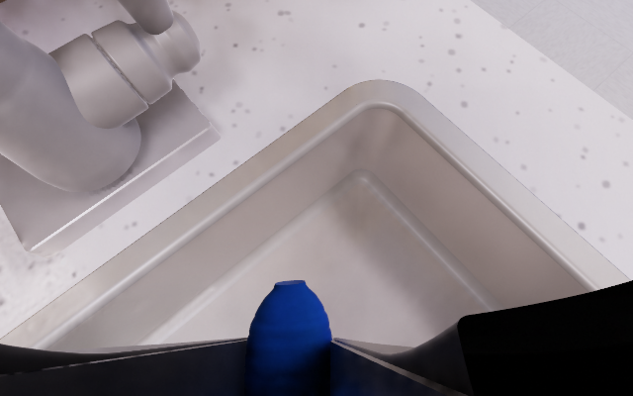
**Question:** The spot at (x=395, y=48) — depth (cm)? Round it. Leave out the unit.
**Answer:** 16

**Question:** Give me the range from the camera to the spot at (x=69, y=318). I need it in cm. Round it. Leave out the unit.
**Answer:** 12

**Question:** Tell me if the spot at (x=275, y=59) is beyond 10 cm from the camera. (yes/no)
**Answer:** yes

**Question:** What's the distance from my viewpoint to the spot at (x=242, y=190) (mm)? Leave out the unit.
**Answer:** 137

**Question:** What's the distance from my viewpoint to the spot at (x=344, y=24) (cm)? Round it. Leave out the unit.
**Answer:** 17

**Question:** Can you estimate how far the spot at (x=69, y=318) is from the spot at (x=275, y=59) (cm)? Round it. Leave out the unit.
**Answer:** 15

